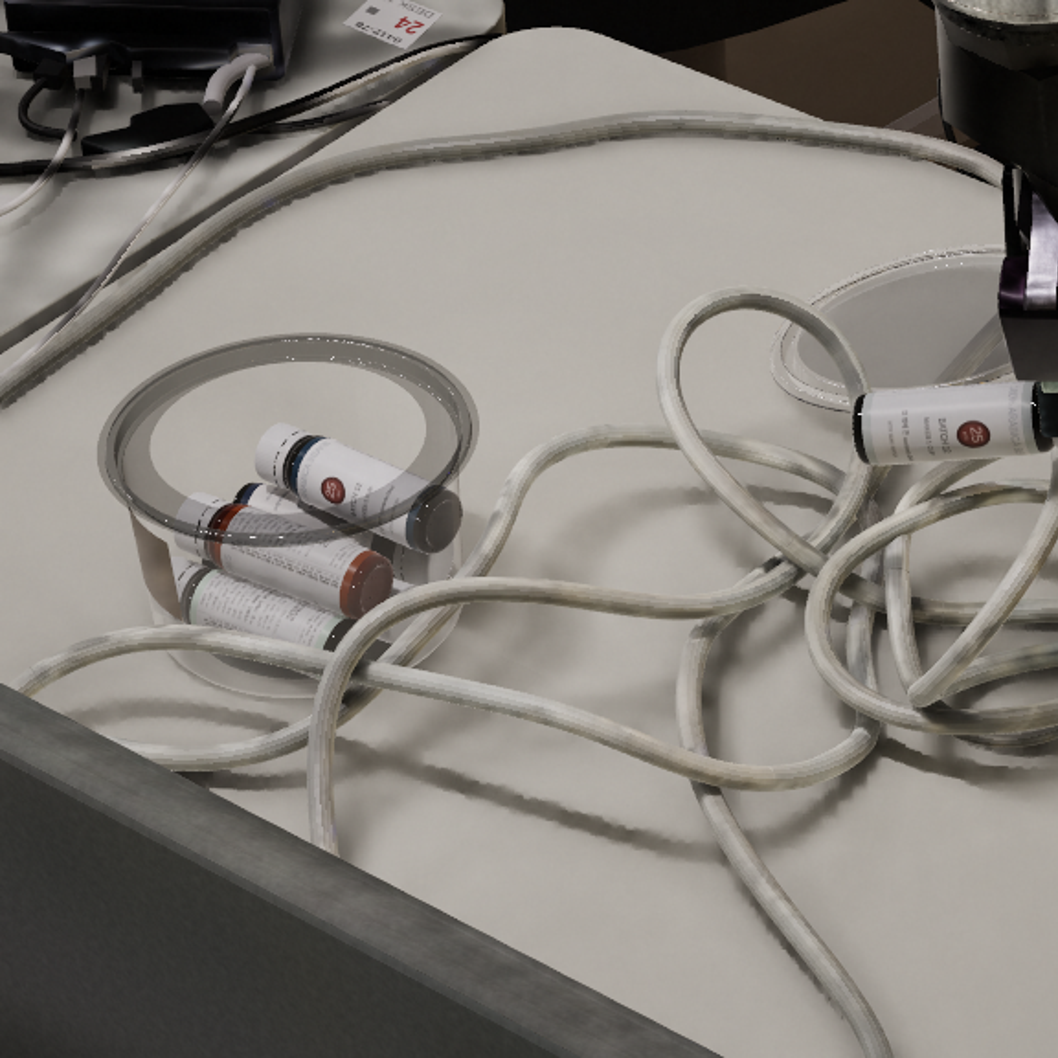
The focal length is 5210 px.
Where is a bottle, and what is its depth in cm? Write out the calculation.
Position in the image: (945, 427)
Opposite edges: (949, 385), (954, 460)
Span in pixels = sqrt((954 - 949)**2 + (460 - 385)**2) = 75 px
Real span ~ 2.4 cm
Depth = focal length * real span / span in pixels = 5210 * 2.4 / 75 = 166.7 cm
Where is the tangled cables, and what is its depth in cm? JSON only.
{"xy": [1016, 731], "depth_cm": 170.1}
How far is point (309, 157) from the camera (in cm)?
206.2
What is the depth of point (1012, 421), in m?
1.67
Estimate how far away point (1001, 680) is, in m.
1.76
